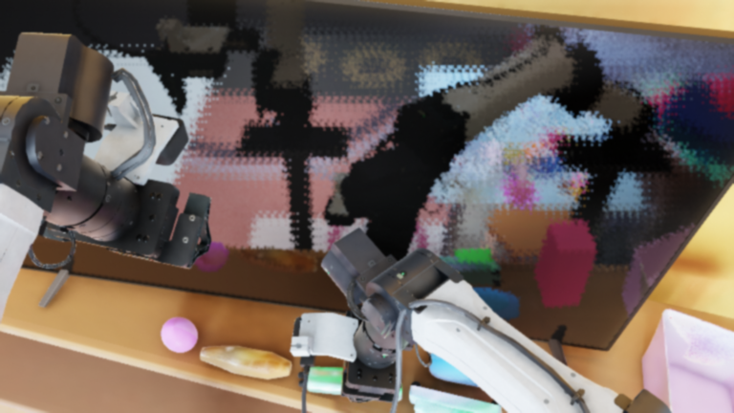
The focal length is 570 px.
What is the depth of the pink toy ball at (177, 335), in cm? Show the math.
True size ≈ 4.9 cm
Edge pixels: (161, 335), (197, 335)
Apparent size = 197 − 161 = 36 px
Distance = focal length × true size / apparent size = 570 × 4.9 / 36 = 77.6 cm
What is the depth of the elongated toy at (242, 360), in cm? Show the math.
True size ≈ 12.9 cm
Edge pixels: (200, 353), (291, 369)
Apparent size = √((291 − 200)² + (369 − 353)²) = 92 px
Distance = focal length × true size / apparent size = 570 × 12.9 / 92 = 79.9 cm
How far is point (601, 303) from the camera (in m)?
0.737
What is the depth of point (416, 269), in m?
0.549
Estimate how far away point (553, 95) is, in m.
0.512
